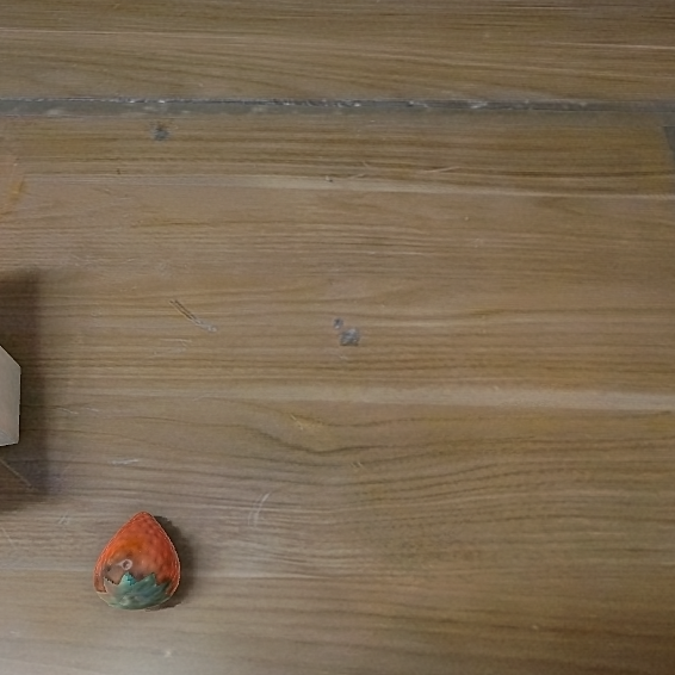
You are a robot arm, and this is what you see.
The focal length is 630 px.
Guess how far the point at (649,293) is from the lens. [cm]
44.4 cm.

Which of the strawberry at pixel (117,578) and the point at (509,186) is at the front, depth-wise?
The strawberry at pixel (117,578).

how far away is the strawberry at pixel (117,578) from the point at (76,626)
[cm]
5.3 cm.

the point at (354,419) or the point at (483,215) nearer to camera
The point at (354,419).

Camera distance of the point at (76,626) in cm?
33.2 cm.

